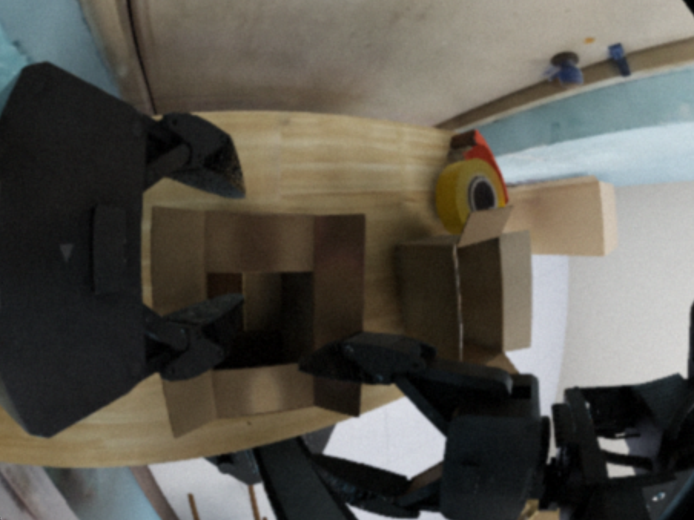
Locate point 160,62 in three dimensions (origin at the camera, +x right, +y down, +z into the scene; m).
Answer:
(-0.298, -0.317, 0.335)

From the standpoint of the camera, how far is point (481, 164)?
43.6 centimetres

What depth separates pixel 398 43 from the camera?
406 millimetres

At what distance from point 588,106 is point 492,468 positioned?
73.3 centimetres

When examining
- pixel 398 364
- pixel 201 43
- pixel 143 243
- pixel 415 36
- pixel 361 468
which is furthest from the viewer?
pixel 415 36

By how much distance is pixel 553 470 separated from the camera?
116mm

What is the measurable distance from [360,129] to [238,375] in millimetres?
343

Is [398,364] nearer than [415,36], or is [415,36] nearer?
[398,364]

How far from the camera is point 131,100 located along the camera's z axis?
359 mm

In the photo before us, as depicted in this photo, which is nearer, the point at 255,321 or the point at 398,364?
the point at 398,364

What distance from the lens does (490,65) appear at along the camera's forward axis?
18.28 inches

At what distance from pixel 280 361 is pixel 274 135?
28.0 cm

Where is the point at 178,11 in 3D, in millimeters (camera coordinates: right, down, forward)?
(-213, -317, 240)

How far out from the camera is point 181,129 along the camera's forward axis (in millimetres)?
100

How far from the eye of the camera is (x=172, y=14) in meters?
0.24

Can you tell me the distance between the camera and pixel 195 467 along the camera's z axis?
0.95 metres

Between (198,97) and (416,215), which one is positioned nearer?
(416,215)

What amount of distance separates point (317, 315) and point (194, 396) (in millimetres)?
123

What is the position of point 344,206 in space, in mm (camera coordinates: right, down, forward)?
(-3, -70, 385)

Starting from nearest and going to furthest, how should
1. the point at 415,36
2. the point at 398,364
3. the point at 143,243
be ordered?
the point at 398,364
the point at 143,243
the point at 415,36

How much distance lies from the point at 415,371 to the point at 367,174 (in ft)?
1.01

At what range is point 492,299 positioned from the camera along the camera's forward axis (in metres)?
0.39

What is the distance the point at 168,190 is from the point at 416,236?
0.35 meters
